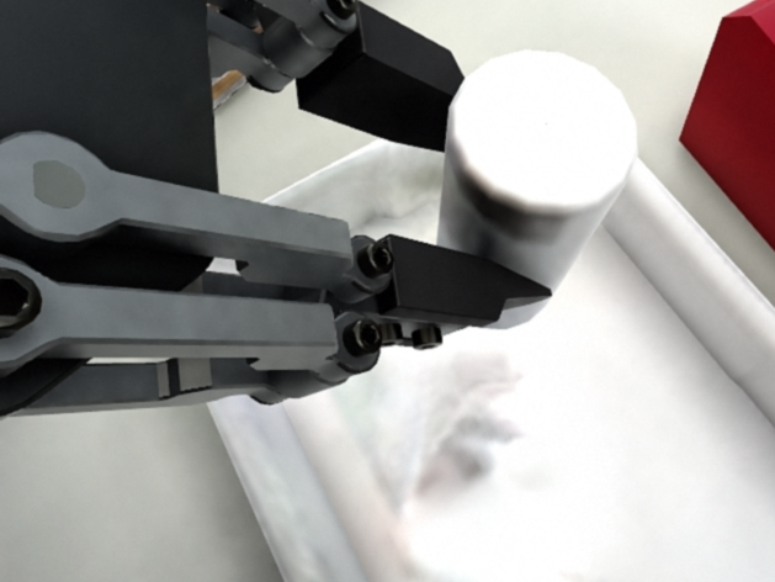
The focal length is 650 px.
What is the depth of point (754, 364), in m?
0.241
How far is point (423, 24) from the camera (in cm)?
34.6
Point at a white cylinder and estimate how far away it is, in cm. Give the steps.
Location: (536, 178)
Edge pixels: (447, 126), (615, 199)
Span in the image = √((615 − 447)² + (199 − 126)²) = 183 px
True span ≈ 3.3 cm
Distance = focal length × true span / span in the image = 650 × 3.3 / 183 = 11.7 cm
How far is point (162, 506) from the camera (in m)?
0.263
